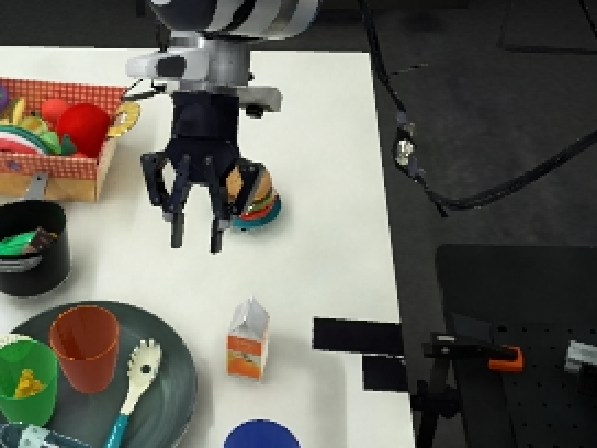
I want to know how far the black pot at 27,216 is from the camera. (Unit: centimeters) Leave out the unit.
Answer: 114.2
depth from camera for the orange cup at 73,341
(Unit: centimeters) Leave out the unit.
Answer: 101.7
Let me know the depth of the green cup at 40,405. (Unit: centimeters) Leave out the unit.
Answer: 92.9
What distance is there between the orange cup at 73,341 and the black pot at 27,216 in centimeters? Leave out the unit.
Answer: 21.7
